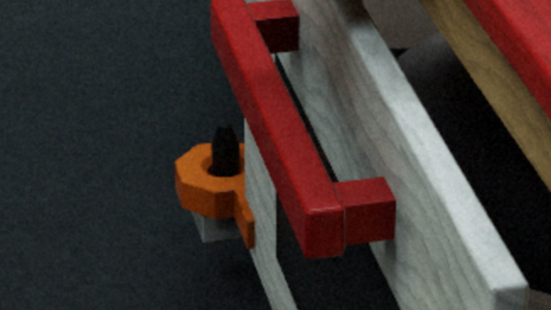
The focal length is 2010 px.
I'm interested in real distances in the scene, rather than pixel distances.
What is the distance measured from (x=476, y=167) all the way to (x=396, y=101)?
0.06 m

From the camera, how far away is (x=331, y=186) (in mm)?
338

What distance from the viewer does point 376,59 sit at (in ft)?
1.14

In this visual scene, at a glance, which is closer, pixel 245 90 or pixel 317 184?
pixel 317 184

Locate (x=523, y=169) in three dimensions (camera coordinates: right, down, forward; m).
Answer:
(0.047, 0.003, 0.381)

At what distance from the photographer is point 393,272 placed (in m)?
0.34

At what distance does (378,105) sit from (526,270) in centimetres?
5.0

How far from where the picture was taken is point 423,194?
31.8 cm

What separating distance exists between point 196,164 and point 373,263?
140 mm

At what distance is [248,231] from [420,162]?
0.512ft

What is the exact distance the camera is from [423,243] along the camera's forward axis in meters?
0.32

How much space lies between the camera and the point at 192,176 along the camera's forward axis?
487mm

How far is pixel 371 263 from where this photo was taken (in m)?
0.36

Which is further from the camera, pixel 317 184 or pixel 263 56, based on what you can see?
pixel 263 56

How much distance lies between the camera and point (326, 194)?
0.34 metres

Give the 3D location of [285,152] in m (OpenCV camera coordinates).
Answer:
(0.002, 0.000, 0.347)

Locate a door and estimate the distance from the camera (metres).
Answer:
(411, 299), 0.333 metres
